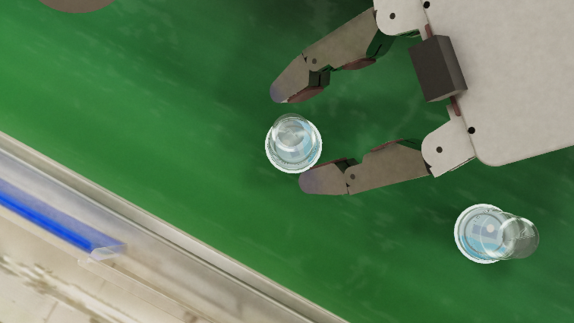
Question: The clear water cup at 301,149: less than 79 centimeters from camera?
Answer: Yes

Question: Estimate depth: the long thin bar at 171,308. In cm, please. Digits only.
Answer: 43.1

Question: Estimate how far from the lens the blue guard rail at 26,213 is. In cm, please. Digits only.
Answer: 43.5

